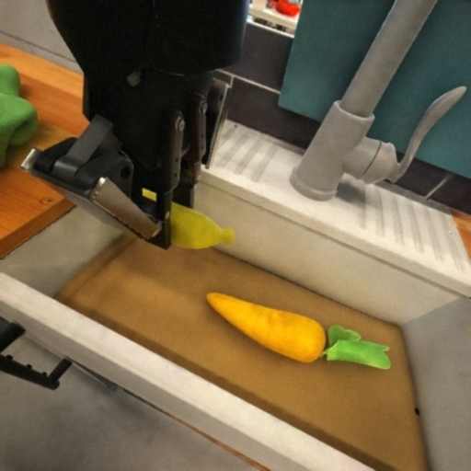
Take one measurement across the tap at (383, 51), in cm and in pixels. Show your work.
Real size ≈ 2.2 cm
Endpoints: (371, 44), (400, 61)
Apparent size = √((400 − 371)² + (61 − 44)²) = 34 px
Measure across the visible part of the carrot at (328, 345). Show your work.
Real size ≈ 14.5 cm
Endpoints: (222, 316), (389, 363)
Apparent size = √((389 − 222)² + (363 − 316)²) = 173 px
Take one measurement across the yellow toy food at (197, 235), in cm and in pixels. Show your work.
Real size ≈ 2.8 cm
Endpoints: (192, 248), (205, 215)
Apparent size = √((205 − 192)² + (248 − 215)²) = 35 px
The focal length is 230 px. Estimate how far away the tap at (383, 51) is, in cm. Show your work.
Distance = focal length × real size ÷ apparent size = 230 × 2.2 ÷ 34 = 14.9 cm
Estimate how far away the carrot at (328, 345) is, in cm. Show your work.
Distance = focal length × real size ÷ apparent size = 230 × 14.5 ÷ 173 = 19.3 cm
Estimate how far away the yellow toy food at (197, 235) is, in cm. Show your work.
Distance = focal length × real size ÷ apparent size = 230 × 2.8 ÷ 35 = 18.4 cm
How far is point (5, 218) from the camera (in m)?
0.145
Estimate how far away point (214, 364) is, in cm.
19.1
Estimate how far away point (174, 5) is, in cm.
6.9
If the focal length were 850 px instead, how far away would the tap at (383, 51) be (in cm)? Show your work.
Distance = focal length × real size ÷ apparent size = 850 × 2.2 ÷ 34 = 55.0 cm
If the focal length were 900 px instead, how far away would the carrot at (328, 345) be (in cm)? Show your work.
Distance = focal length × real size ÷ apparent size = 900 × 14.5 ÷ 173 = 75.4 cm
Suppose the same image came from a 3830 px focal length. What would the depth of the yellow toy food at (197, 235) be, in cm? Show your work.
Distance = focal length × real size ÷ apparent size = 3830 × 2.8 ÷ 35 = 306.4 cm
